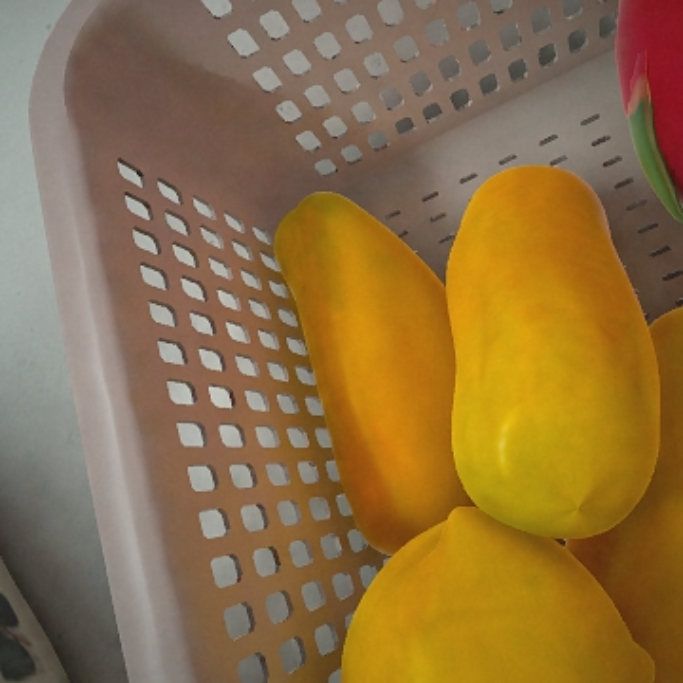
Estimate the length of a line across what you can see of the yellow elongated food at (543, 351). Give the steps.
True size ≈ 4.4 cm
Edges: (455, 355), (654, 348)
Apparent size = sqrt((654 - 455)^2 + (355 - 348)^2) = 199 px
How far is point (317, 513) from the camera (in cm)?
23.5
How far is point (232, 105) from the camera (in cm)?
21.0
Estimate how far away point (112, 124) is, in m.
0.180
